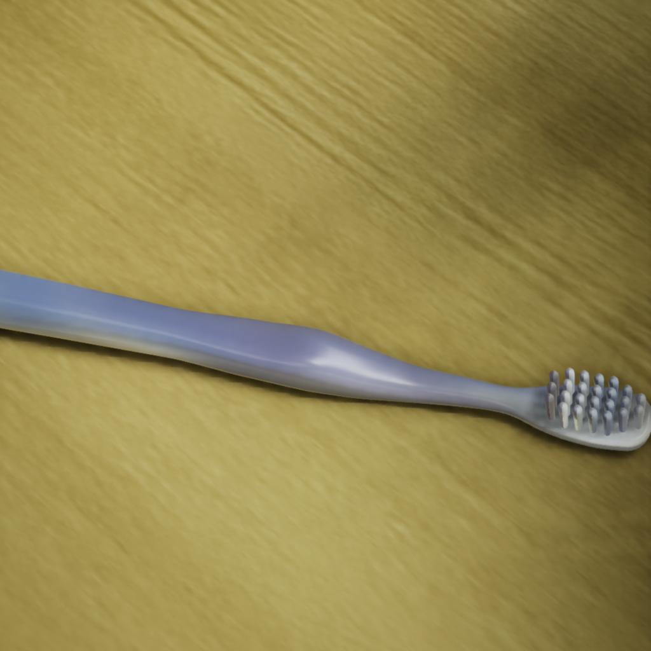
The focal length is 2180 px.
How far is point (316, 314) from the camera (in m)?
0.536
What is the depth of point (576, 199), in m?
0.565
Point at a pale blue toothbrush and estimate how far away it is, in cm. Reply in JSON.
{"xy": [151, 325], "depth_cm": 51.5}
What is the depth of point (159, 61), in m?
0.594
